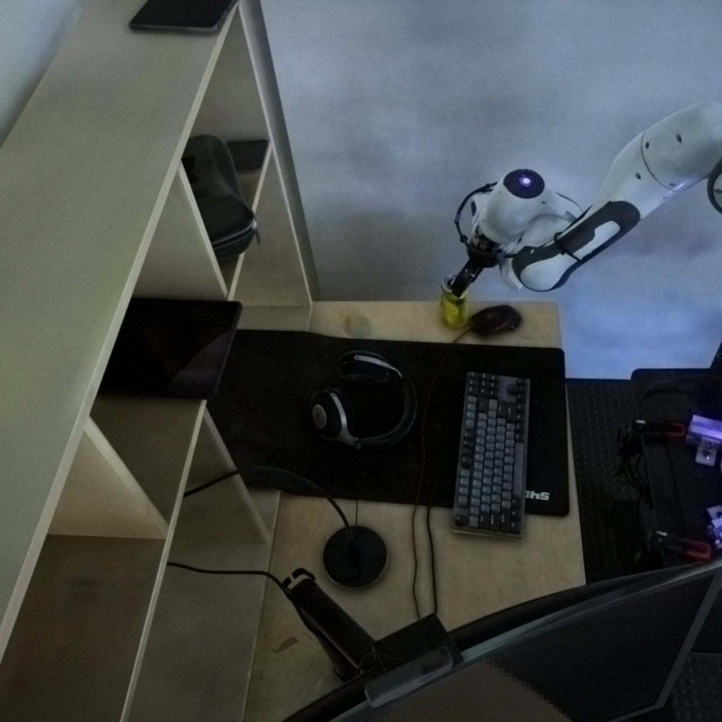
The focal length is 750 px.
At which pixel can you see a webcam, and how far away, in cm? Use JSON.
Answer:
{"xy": [417, 651], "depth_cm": 77.3}

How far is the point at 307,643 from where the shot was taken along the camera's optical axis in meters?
1.32

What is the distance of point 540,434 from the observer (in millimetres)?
1528

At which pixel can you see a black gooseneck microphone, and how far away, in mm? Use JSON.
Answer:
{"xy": [350, 572], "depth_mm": 1373}

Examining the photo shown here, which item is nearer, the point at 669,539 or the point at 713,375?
the point at 669,539

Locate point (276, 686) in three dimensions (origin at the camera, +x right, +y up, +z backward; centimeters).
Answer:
(-14.4, -55.5, -128.7)

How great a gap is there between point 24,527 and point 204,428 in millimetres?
455

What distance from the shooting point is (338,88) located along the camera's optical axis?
1.72 metres

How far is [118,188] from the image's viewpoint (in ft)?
3.03

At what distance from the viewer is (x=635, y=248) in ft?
6.62

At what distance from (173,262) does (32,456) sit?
18.88 inches

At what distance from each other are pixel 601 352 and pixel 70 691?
1924mm

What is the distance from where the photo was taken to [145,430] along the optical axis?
1.04 metres

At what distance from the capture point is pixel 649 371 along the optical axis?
64.27 inches

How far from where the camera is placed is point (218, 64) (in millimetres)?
1291

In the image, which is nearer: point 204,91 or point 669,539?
point 204,91

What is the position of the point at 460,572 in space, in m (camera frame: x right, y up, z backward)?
(0.182, -0.386, -1.376)

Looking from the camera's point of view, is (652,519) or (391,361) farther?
(652,519)

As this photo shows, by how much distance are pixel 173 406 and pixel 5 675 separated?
382 millimetres
